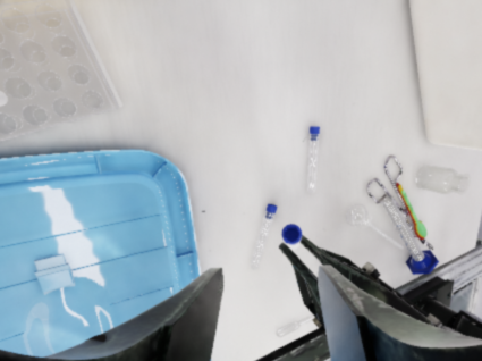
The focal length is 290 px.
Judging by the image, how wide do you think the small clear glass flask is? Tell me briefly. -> Something like 45 mm.
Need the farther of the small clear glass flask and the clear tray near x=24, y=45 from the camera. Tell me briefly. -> the small clear glass flask
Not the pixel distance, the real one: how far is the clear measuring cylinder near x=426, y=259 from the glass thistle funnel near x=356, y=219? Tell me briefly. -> Approximately 183 mm.
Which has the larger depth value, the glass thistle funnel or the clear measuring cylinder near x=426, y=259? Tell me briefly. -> The clear measuring cylinder is further.
